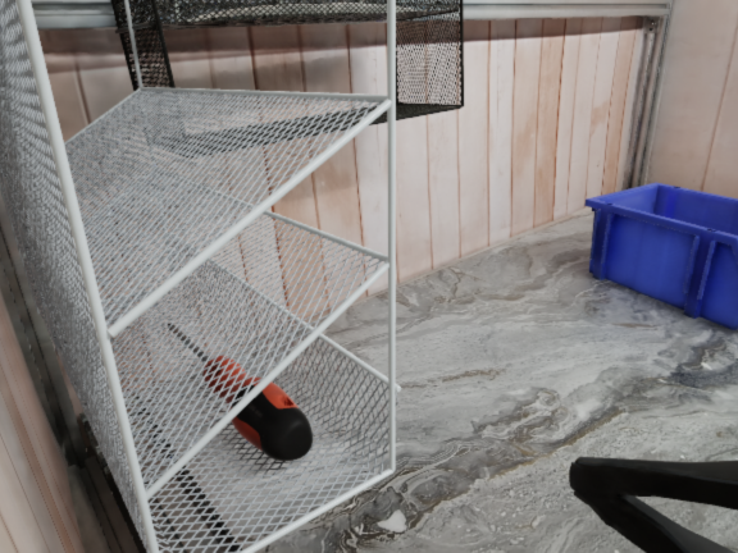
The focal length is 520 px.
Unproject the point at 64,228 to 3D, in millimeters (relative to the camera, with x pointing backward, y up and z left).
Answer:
(-158, 15, 94)

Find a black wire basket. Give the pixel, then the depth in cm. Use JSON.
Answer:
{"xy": [155, 14], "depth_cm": 37.1}

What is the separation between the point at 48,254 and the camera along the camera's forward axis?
215 millimetres

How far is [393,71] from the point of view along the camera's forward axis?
192mm

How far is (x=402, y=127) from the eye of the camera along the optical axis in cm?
75.8

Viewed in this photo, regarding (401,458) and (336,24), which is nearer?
(401,458)

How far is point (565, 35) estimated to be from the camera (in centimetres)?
94.6

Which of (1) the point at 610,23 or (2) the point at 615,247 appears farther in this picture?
(1) the point at 610,23

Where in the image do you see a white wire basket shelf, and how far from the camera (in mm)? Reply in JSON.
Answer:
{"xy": [9, 64], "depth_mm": 164}

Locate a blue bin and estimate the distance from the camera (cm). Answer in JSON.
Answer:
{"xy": [683, 242], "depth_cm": 64.3}

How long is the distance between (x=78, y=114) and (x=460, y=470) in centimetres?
47.4

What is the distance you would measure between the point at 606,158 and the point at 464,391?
2.728 feet

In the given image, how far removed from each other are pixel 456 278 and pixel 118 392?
0.66m

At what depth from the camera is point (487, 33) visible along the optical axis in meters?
0.82

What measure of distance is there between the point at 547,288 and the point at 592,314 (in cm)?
8.4

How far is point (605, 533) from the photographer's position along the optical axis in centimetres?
37.7

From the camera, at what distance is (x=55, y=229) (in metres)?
0.18

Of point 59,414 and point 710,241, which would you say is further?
point 710,241

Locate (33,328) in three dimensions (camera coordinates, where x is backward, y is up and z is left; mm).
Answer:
(-487, -50, 320)

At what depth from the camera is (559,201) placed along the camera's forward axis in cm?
106.9
